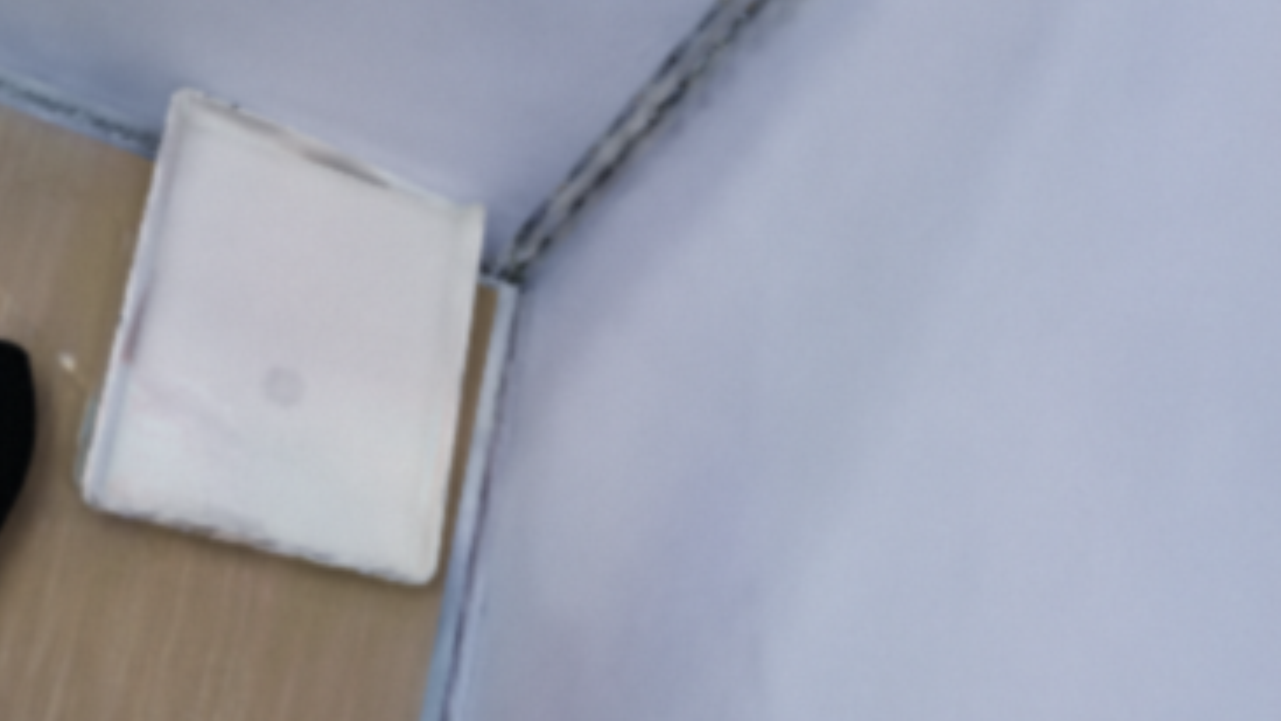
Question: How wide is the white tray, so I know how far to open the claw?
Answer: 0.29 m

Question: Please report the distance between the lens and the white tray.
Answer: 1.24 m

